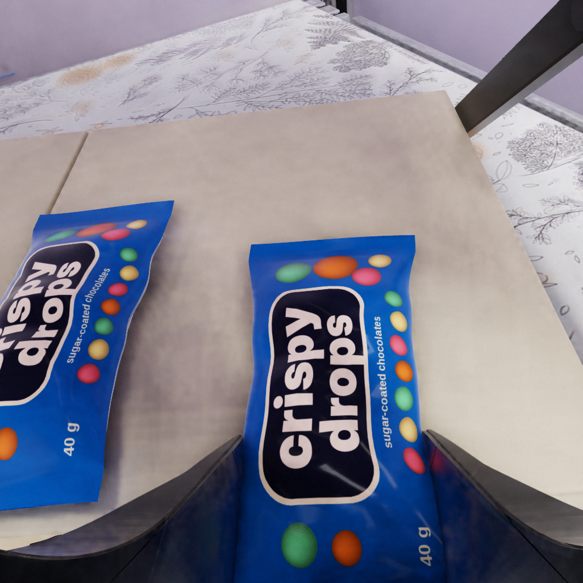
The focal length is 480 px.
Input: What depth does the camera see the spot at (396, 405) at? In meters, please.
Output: The spot at (396, 405) sits about 0.138 m away.
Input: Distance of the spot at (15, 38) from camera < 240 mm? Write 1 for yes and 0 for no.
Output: 0
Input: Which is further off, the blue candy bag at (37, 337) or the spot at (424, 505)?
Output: The blue candy bag at (37, 337) lies farther out.
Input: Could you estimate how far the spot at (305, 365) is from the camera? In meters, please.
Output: The depth is 0.144 m.
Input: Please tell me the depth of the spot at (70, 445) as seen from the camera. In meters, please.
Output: About 0.146 m from the camera.
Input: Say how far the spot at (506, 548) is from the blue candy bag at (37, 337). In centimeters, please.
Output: ~15.7 cm
